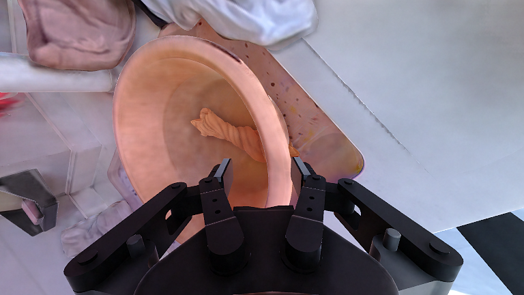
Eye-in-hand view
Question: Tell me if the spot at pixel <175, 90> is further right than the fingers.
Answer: no

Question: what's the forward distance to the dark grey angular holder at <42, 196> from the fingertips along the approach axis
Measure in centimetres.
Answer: 12.6 cm

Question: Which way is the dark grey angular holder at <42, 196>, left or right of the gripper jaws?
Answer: left

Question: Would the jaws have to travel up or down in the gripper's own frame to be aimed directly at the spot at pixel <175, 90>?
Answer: up

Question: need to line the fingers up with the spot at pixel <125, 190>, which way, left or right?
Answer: left

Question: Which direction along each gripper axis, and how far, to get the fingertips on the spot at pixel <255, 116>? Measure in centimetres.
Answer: left by 0.6 cm, up by 4.2 cm, forward by 3.8 cm

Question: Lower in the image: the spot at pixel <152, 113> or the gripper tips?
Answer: the gripper tips

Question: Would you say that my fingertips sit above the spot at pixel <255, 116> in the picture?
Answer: no

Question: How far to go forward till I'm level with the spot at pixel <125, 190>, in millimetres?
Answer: 232 mm

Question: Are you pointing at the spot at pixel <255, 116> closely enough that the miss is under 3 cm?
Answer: no

